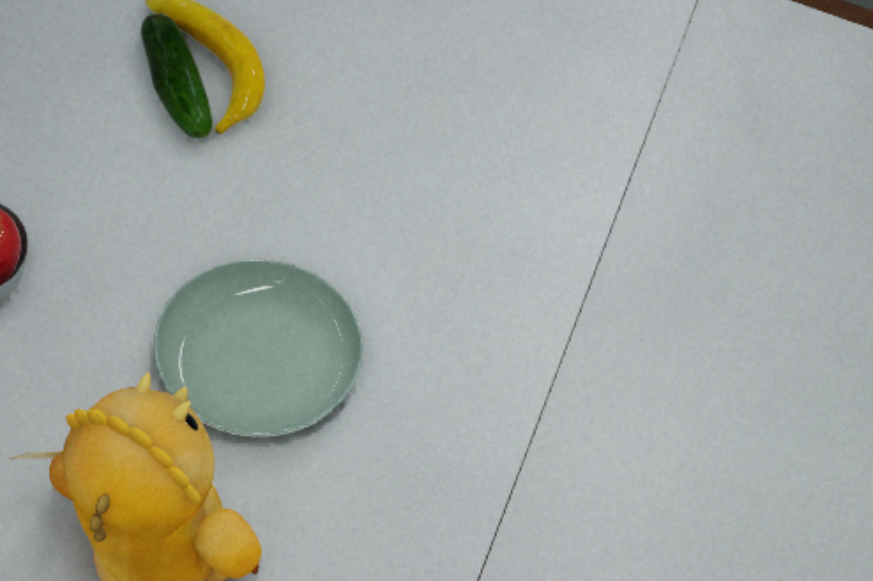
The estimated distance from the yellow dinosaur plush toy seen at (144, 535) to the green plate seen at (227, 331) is 1.1 ft.
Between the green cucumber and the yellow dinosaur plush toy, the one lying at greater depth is the green cucumber.
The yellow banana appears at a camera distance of 6.4 ft.
